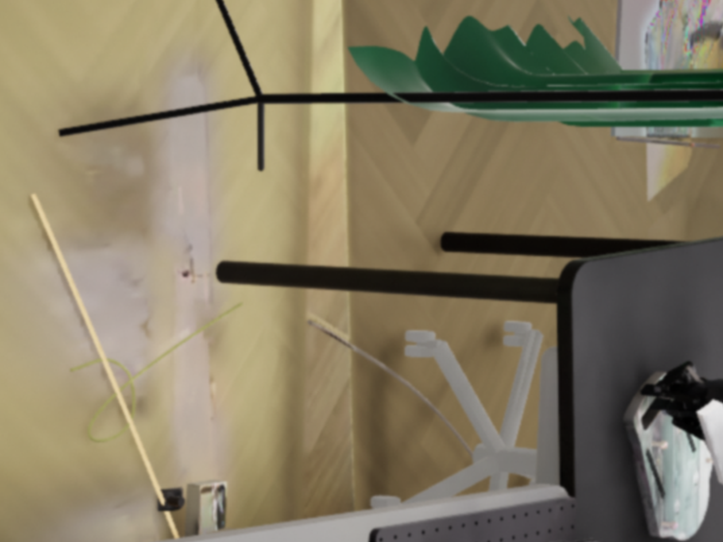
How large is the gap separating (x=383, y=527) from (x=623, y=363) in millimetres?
623

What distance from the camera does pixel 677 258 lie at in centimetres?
339.4

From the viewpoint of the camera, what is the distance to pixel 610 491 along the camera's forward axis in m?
3.27

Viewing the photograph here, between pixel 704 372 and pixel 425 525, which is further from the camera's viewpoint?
pixel 704 372

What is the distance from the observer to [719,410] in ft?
10.26

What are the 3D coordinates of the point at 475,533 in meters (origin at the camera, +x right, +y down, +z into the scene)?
(0.158, 0.363, 2.973)

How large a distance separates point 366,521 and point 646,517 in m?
0.70

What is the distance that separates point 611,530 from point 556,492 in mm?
178

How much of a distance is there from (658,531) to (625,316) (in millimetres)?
350

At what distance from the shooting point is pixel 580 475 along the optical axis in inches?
126.11

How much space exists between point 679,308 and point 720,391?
243 millimetres

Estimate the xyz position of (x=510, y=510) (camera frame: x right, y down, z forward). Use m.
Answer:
(0.211, 0.338, 3.036)

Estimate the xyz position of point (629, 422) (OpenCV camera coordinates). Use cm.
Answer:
(40.9, 23.2, 328.0)

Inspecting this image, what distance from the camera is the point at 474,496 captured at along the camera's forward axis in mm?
3005

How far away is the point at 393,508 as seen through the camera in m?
2.87

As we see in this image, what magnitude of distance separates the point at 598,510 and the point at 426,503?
1.378 ft

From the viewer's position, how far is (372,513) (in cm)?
282.4

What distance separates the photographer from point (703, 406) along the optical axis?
3.24 m

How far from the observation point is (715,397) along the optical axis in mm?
3197
